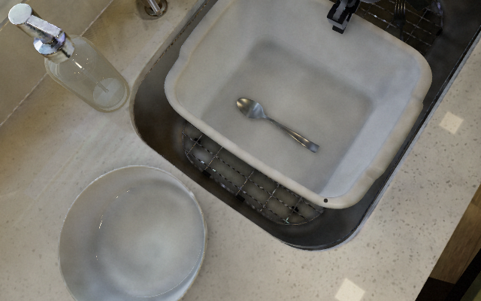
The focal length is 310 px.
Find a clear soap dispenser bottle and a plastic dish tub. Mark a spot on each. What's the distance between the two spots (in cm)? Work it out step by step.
Clear soap dispenser bottle: pixel (92, 83), depth ≈ 39.5 cm
Plastic dish tub: pixel (249, 74), depth ≈ 67.8 cm
Difference in the image plane ≈ 21.9 cm
Depth difference = 67.8 − 39.5 = 28.3 cm
Straight-line distance = √(difference in the image plane² + depth difference²) = √(21.9² + 28.3²) = 35.8 cm
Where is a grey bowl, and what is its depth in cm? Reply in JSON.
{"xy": [160, 241], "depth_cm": 42.8}
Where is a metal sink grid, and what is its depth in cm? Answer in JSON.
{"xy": [195, 141], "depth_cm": 68.9}
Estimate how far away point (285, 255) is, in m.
0.421
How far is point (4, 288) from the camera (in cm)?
42.9
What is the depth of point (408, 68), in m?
0.539
